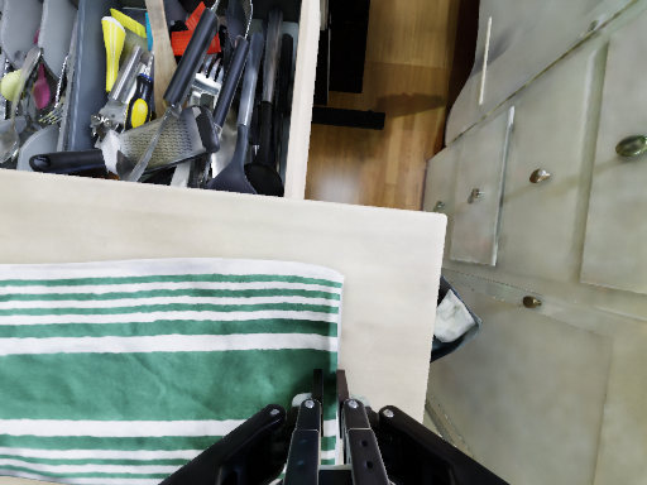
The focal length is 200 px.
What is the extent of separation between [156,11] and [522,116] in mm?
819

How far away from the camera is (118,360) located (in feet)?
0.52

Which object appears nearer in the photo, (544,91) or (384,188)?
(544,91)

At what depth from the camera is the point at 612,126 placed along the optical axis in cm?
36.0

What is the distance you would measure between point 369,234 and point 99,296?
21.6 cm

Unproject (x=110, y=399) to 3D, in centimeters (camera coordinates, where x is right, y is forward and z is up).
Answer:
(-16.8, 15.9, -12.4)

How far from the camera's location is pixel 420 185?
106.6cm

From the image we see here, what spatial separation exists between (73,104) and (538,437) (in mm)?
1050

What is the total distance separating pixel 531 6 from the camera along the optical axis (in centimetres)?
53.6

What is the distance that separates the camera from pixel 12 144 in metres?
0.33

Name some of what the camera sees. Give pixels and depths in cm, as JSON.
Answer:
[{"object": "hand grater", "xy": [188, 129], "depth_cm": 28.2}, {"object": "black handled utensil", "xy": [282, 106], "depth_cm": 32.1}, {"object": "kitchen drawer", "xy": [480, 155], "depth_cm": 67.2}, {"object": "open drawer", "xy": [295, 161], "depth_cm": 25.3}, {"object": "silver can opener", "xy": [111, 119], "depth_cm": 31.7}]

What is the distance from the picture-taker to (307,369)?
0.510 feet

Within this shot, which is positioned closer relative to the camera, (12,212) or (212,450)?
(212,450)

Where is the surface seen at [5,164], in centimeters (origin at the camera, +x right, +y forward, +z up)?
(-52.4, 33.3, 12.8)

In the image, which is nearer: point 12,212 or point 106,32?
point 12,212

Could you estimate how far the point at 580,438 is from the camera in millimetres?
364

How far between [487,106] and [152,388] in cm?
100.7

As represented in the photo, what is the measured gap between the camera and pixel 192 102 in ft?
0.93
